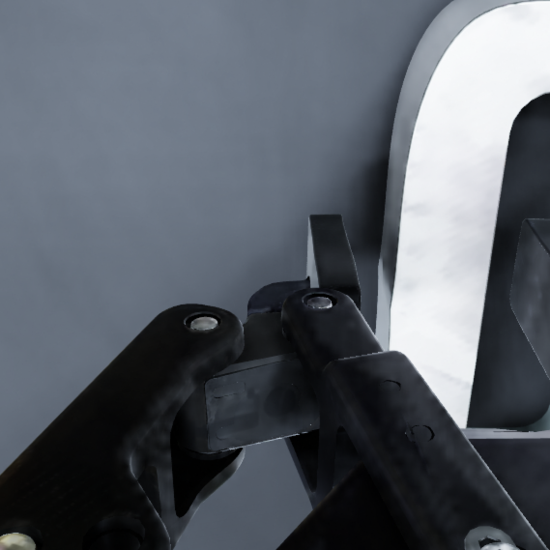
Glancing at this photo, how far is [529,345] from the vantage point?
198mm

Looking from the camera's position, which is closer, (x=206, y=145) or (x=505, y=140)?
(x=505, y=140)

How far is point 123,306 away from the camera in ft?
0.633

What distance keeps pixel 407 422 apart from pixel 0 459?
0.158 meters

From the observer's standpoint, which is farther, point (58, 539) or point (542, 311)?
point (542, 311)

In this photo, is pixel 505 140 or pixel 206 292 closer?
pixel 505 140

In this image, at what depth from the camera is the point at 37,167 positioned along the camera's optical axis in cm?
17.7

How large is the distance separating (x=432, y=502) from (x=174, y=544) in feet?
0.156

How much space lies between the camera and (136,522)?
0.082 meters

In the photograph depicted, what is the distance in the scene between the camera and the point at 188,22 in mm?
162

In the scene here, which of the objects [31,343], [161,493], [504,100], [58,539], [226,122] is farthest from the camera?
[31,343]

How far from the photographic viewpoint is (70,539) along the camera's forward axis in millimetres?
80

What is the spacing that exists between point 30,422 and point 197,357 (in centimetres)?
11.6

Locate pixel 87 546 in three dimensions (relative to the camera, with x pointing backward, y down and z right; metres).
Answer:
(-0.082, 0.028, -0.019)

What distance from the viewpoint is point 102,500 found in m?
0.085

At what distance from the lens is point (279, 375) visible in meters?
0.121

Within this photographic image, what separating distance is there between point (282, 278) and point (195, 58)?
56 mm

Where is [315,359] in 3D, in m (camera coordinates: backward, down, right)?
(-0.110, 0.012, 0.006)

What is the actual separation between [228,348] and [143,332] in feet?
0.043

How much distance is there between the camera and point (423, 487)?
0.266 feet

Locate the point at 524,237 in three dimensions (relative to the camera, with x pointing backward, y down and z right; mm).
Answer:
(-164, -8, 53)

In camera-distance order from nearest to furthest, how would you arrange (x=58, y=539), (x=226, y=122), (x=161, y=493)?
(x=58, y=539) < (x=161, y=493) < (x=226, y=122)

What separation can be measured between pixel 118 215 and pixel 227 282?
1.20 inches
